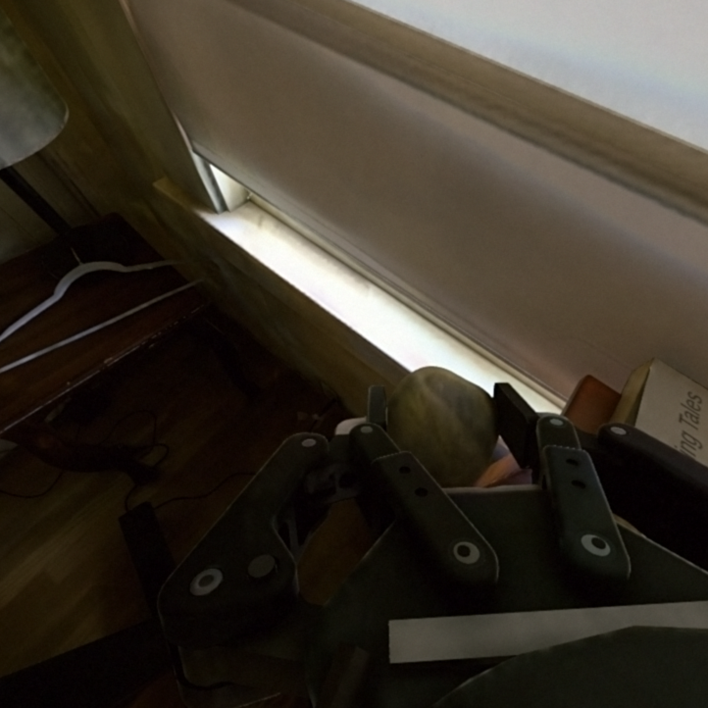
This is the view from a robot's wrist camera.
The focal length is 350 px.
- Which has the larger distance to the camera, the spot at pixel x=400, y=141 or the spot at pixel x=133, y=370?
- the spot at pixel x=133, y=370
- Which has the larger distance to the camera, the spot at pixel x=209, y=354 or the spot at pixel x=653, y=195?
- the spot at pixel x=209, y=354
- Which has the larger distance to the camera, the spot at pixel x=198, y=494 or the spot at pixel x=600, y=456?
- the spot at pixel x=198, y=494
